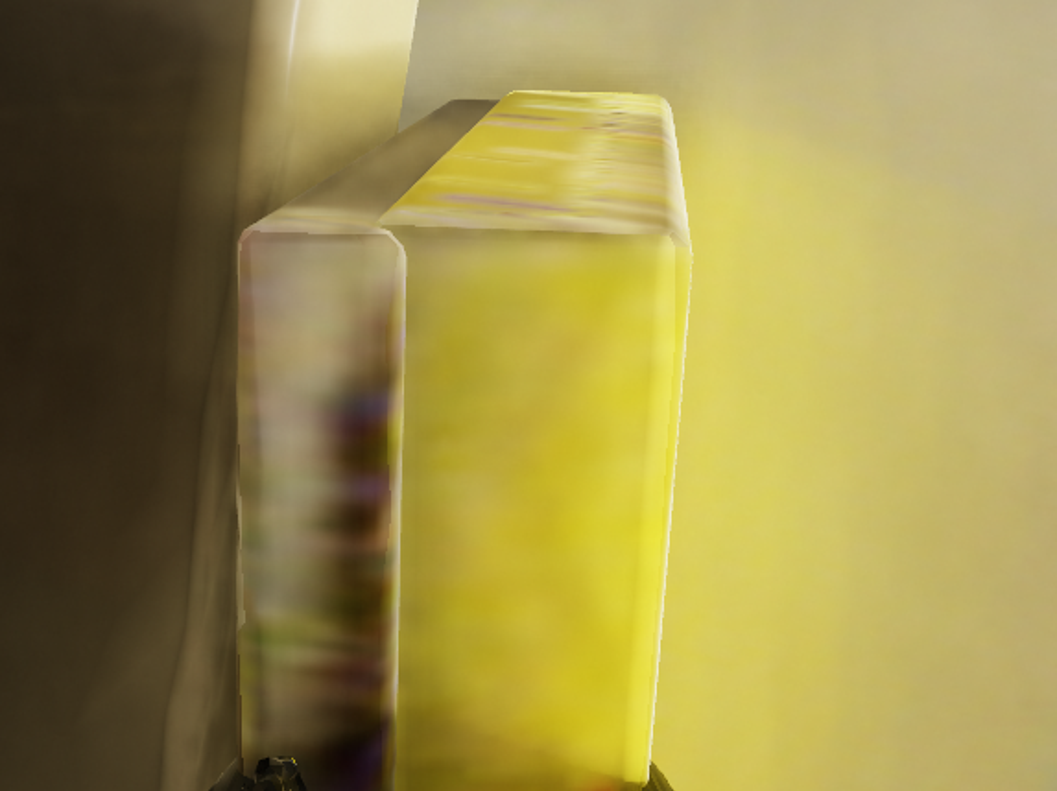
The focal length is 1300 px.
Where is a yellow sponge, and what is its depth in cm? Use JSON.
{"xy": [379, 410], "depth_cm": 7.4}
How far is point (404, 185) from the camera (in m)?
0.086
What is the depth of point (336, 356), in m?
0.073
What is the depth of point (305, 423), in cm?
7.4
